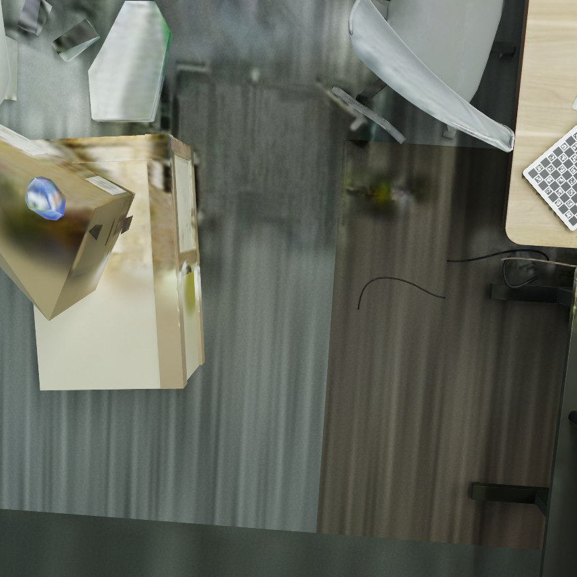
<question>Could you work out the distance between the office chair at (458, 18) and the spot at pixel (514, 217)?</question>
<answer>2.1 ft</answer>
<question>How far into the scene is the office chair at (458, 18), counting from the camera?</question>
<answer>5.1 ft</answer>
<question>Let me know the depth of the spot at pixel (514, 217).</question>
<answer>4.6 ft</answer>
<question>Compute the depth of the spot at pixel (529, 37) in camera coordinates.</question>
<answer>4.4 ft</answer>
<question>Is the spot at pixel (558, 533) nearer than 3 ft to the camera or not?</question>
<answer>no</answer>
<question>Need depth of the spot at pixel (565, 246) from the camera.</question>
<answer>4.6 ft</answer>
